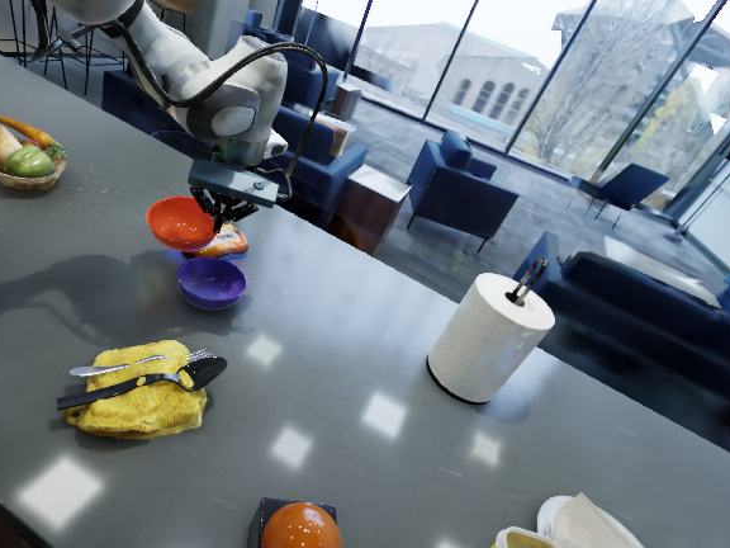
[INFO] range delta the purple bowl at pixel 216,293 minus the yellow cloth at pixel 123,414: 32.8 centimeters
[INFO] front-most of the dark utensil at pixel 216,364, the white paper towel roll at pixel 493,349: the dark utensil
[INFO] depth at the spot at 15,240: 78.9 centimeters
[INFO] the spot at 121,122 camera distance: 137.6 centimeters
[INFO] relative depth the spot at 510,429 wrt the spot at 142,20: 37.1 centimeters
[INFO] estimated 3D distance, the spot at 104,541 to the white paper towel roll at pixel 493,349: 65.8 centimeters
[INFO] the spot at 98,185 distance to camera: 103.9 centimeters
